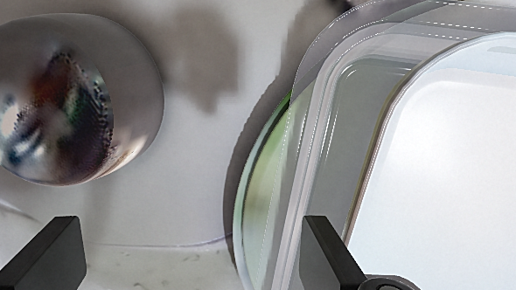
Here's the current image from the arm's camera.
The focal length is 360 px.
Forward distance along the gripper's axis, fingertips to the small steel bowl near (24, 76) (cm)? 6.2
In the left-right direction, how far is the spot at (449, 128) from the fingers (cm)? 11.2 to the right
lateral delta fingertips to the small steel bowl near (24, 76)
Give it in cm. 8.0 to the left
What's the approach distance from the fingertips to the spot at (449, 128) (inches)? 2.0
